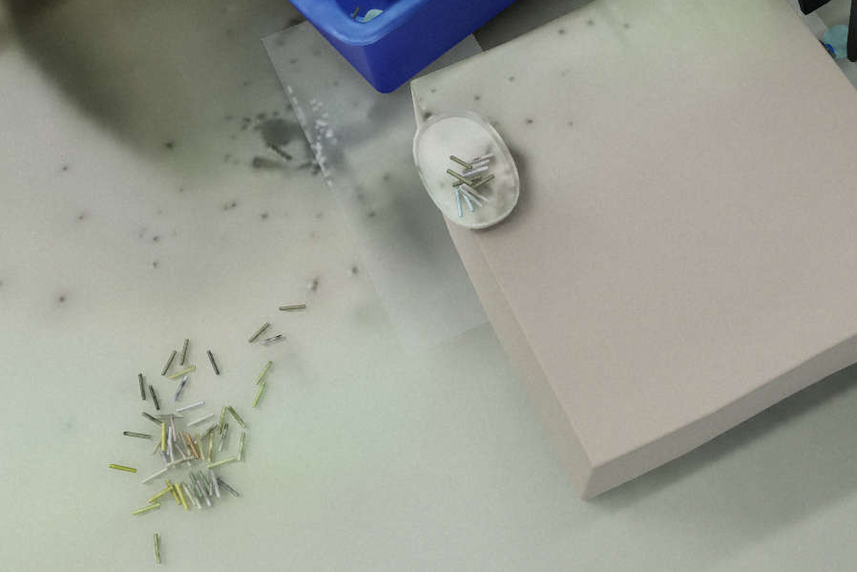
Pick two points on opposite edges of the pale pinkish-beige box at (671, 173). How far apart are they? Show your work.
Actual size ≈ 15.4 cm
Opposite edges: (587, 4), (783, 398)
Size in pixels = √((783 − 587)² + (398 − 4)²) = 440 px
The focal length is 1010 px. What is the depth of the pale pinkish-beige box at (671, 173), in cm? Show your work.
Depth = focal length × actual size ÷ size in pixels = 1010 × 15.4 ÷ 440 = 35.4 cm
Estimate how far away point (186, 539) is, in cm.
35.5
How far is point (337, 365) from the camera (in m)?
0.379
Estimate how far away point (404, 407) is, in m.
0.370
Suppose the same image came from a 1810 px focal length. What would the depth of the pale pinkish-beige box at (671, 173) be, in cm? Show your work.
Depth = focal length × actual size ÷ size in pixels = 1810 × 15.4 ÷ 440 = 63.4 cm
